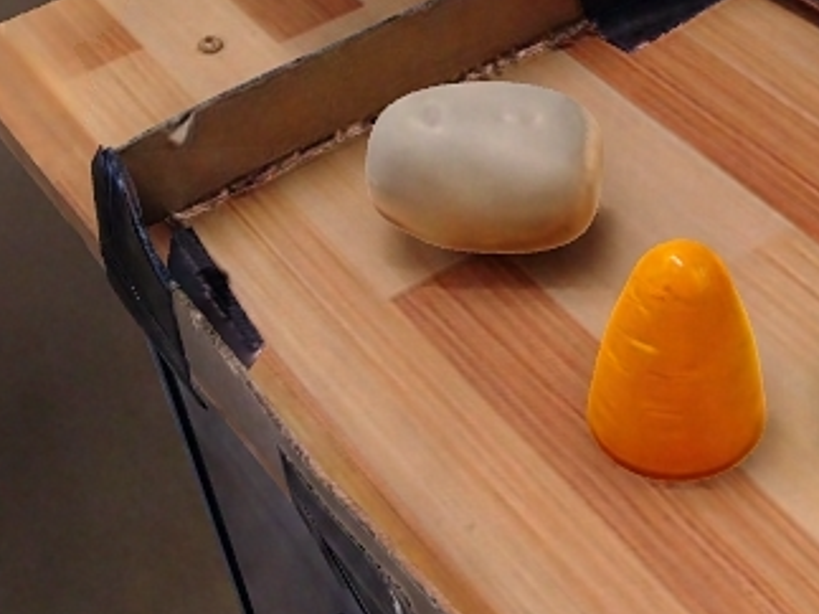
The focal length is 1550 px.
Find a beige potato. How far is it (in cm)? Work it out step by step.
Pixel: (447, 150)
Endpoints: (365, 167), (603, 167)
Size in the image = 603 - 365 = 238 px
Actual size: about 5.4 cm
Depth = focal length * actual size / size in the image = 1550 * 5.4 / 238 = 35.2 cm
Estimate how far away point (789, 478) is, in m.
0.317
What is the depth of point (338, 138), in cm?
40.3
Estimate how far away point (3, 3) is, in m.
0.536
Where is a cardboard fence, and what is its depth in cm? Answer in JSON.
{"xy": [475, 34], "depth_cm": 41.2}
